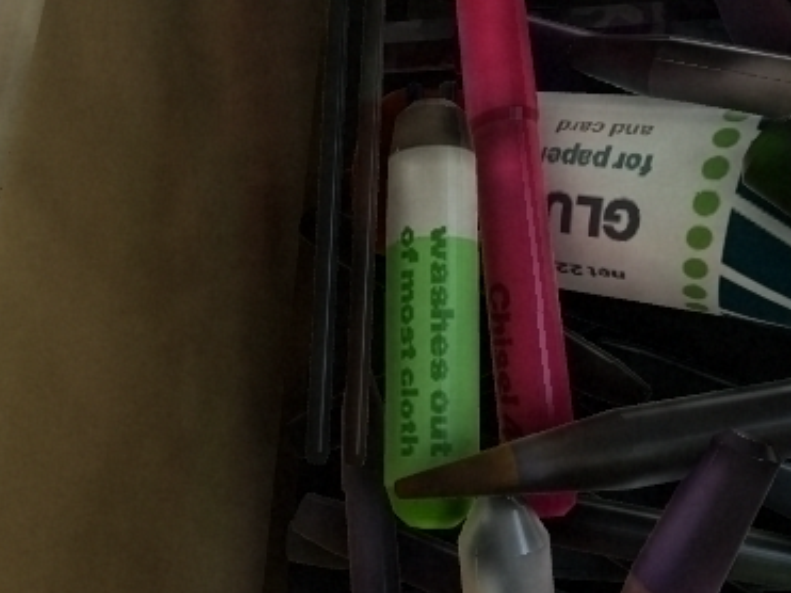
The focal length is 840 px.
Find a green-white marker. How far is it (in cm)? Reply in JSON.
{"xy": [427, 274], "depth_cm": 10.1}
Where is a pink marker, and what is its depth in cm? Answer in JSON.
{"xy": [512, 141], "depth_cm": 10.5}
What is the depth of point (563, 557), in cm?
13.1
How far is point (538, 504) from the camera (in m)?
0.103
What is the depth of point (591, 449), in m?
0.089
